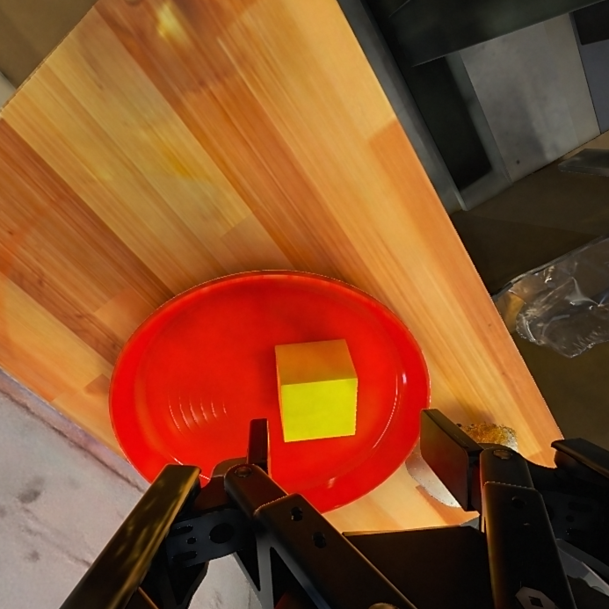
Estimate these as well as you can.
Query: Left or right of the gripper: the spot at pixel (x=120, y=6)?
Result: left
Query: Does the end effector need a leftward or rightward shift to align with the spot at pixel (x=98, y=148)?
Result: left
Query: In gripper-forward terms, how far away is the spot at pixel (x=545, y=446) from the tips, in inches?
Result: around 3.6 in
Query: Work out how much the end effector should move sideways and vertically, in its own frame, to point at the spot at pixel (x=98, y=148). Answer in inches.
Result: left: 4.2 in, up: 4.8 in
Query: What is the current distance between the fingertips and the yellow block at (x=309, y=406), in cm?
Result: around 3.7 cm
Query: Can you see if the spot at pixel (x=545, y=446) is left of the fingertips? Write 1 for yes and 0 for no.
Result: 0
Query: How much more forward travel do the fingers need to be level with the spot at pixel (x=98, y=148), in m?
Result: around 0.025 m
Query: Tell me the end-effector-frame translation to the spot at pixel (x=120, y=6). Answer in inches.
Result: left: 3.5 in, up: 6.6 in, forward: 0.4 in
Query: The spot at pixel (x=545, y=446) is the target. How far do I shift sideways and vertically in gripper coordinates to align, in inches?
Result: right: 6.5 in, down: 2.3 in
